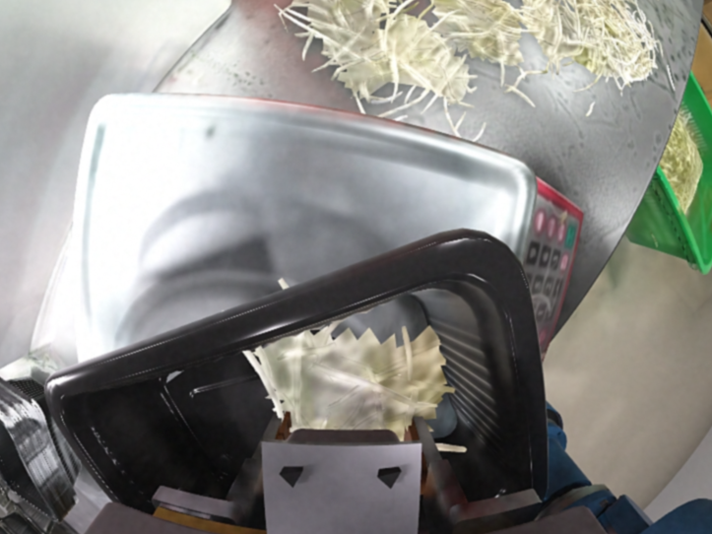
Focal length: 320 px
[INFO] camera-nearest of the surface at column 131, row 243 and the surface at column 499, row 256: the surface at column 499, row 256
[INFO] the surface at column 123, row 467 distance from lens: 97 millimetres
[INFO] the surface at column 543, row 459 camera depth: 84 millimetres
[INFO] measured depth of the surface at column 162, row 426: 129 millimetres
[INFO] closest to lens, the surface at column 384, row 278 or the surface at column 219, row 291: the surface at column 384, row 278
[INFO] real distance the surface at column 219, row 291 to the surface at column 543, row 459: 142 millimetres
